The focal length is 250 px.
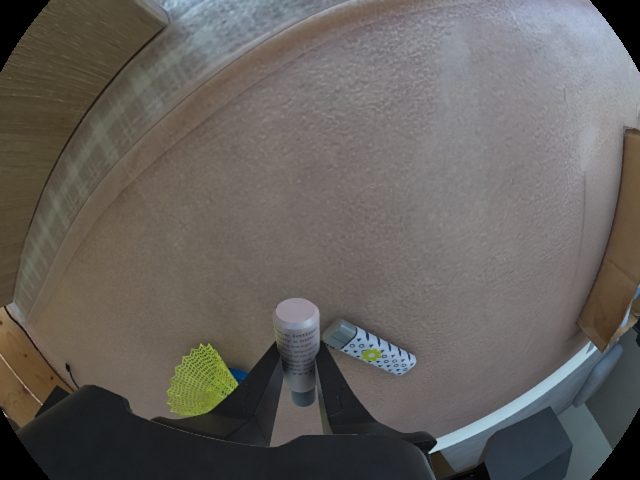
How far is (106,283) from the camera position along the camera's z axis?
0.545 feet

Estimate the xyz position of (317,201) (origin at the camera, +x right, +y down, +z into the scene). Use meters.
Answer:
(-0.001, -0.022, 0.140)

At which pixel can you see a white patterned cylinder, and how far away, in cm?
[376, 352], 17.2 cm

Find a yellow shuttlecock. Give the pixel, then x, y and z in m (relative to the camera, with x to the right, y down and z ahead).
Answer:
(230, 379), at (-0.070, 0.109, 0.164)

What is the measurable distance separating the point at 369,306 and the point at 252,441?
0.12 metres

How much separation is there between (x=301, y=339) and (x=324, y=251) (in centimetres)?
6.6

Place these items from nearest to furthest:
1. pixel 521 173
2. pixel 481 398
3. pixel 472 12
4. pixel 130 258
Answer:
pixel 472 12 → pixel 521 173 → pixel 130 258 → pixel 481 398

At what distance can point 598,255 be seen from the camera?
6.23 inches

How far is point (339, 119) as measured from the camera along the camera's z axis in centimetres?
12.2

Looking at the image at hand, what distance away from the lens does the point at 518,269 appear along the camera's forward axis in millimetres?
161

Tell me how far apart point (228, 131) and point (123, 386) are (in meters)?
0.39

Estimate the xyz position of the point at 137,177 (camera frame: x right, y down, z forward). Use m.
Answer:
(-0.122, -0.042, 0.132)

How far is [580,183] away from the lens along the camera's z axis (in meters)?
0.13

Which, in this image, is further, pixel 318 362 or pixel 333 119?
pixel 333 119

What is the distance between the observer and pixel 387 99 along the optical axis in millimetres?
117

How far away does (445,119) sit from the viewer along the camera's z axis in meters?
0.12

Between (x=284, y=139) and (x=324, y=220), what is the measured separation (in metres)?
0.05

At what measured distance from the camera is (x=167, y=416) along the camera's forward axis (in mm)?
264

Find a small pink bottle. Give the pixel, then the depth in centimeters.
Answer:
[298,333], 9.6 centimeters

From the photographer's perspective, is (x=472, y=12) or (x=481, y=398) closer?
(x=472, y=12)
